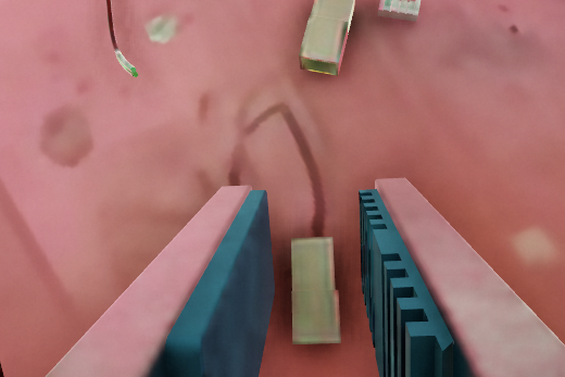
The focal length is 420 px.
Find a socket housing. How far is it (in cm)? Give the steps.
Location: (310, 302)
Endpoints: (314, 237), (316, 343)
Span in pixels = √((316 − 314)² + (343 − 237)²) = 106 px
Physical span ≈ 2.4 cm
Distance from the camera = focal length × physical span ÷ span in pixels = 420 × 2.4 ÷ 106 = 9.5 cm
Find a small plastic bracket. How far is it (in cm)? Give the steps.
Location: (401, 5)
Endpoints: (380, 2), (419, 8)
Span in pixels = √((419 − 380)² + (8 − 2)²) = 39 px
Physical span ≈ 1.1 cm
Distance from the camera = focal length × physical span ÷ span in pixels = 420 × 1.1 ÷ 39 = 11.8 cm
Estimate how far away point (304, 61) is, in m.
0.120
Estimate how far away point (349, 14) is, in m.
0.116
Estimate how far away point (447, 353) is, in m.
0.033
